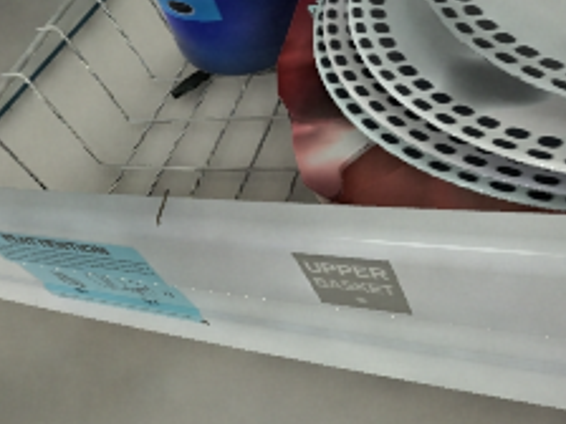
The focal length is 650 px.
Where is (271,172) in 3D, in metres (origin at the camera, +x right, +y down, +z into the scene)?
(-0.007, -0.025, 0.404)

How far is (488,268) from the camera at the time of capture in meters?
0.168

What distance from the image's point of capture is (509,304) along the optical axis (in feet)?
0.587

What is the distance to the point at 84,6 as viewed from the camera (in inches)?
24.53

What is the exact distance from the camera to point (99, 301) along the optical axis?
302mm

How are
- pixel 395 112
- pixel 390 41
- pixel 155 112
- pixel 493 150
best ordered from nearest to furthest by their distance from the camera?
pixel 493 150 → pixel 395 112 → pixel 390 41 → pixel 155 112

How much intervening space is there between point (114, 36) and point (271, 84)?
212 mm

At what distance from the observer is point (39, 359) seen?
0.379 m

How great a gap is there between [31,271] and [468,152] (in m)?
0.203

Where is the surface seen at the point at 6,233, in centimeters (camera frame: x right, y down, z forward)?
(-11.6, 0.9, 26.5)

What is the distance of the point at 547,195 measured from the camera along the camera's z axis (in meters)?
0.232

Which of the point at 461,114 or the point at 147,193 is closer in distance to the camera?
the point at 461,114

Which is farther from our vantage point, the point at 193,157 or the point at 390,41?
the point at 193,157

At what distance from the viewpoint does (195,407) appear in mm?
324

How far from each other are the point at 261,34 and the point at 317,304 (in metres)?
0.260

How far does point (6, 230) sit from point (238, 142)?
19.8 cm

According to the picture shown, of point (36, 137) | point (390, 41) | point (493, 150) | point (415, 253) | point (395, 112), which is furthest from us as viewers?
point (36, 137)

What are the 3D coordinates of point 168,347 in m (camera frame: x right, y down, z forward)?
(-0.062, 0.072, 0.351)

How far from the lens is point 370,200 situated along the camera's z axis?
0.271 meters

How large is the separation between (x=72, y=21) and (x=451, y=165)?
485 millimetres

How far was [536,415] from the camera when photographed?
0.880 ft

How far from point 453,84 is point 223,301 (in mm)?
129

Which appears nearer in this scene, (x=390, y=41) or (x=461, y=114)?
(x=461, y=114)
